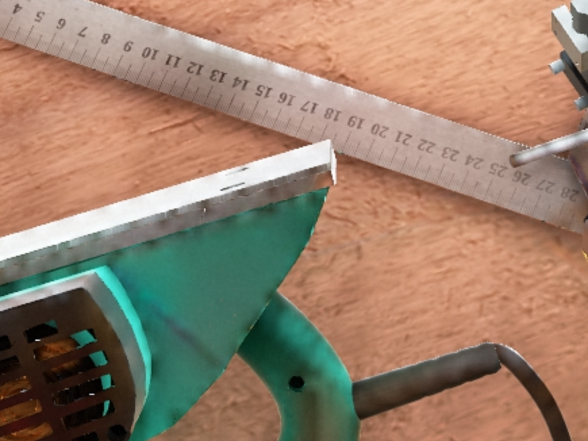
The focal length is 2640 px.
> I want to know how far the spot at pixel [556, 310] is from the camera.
101.3 cm
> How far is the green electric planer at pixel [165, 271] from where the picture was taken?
91.5 cm
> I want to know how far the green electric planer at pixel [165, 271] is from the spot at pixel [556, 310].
17.6 cm
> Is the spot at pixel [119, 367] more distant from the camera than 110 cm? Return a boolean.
false
